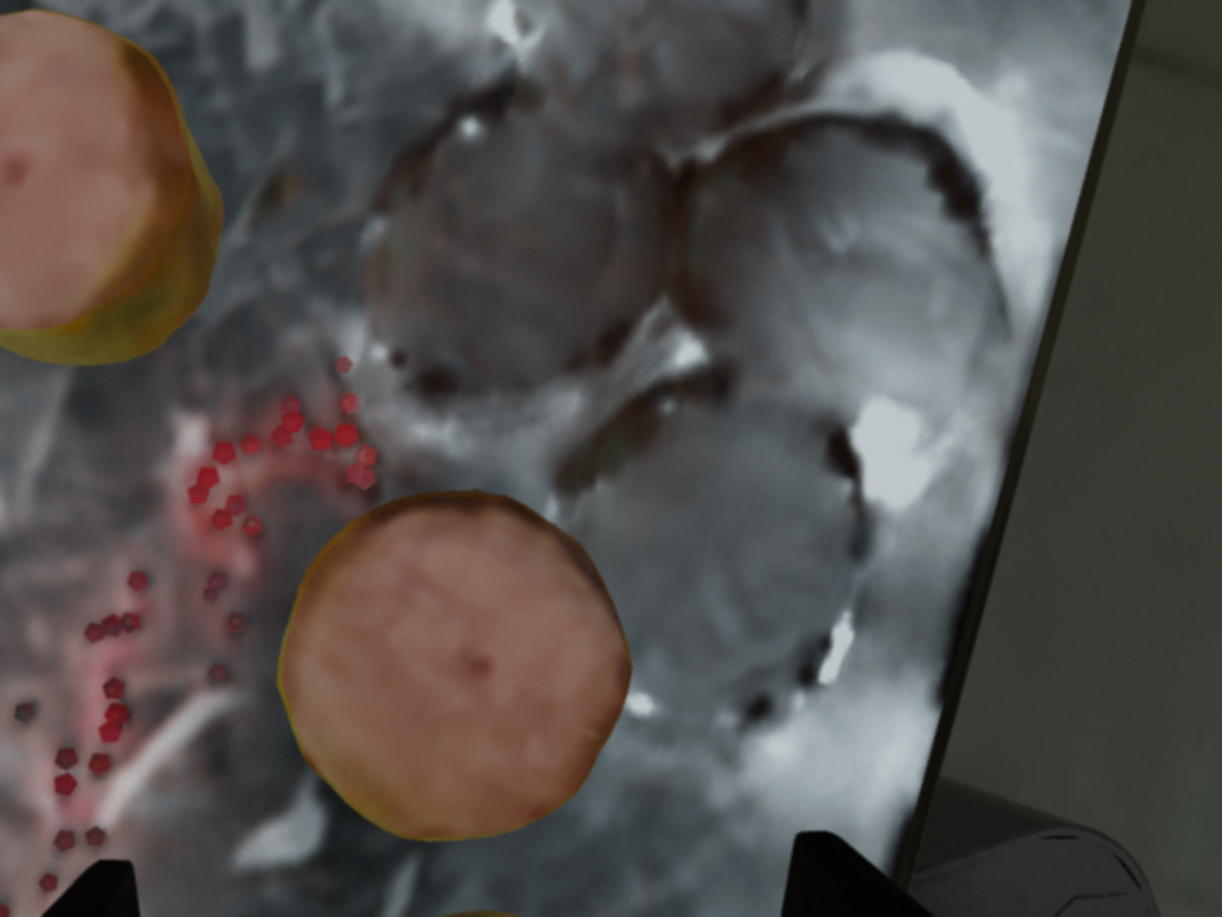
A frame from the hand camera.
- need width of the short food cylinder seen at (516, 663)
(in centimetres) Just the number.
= 3.7
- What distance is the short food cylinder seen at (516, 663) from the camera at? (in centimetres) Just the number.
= 14.7
